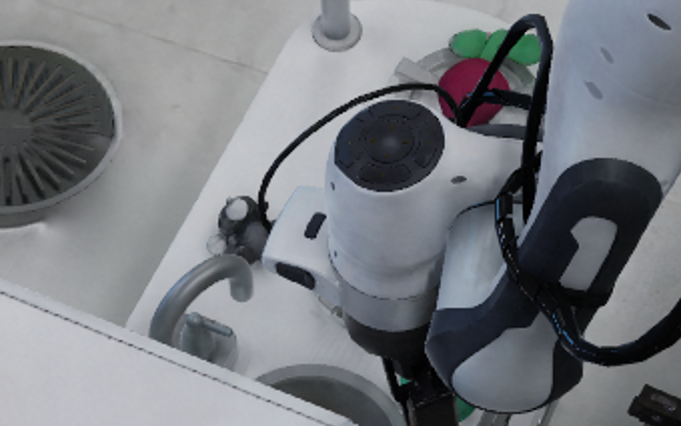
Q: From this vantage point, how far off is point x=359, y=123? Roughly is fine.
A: 6 ft.
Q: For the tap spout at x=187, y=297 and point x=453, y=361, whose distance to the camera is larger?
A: The tap spout at x=187, y=297.
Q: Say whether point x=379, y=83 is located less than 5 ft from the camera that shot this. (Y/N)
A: N.
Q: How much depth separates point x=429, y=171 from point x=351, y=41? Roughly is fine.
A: 2 ft.
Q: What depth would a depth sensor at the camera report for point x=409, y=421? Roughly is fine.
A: 6 ft.
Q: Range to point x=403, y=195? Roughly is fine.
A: 6 ft.
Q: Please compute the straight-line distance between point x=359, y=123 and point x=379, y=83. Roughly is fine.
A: 2 ft.
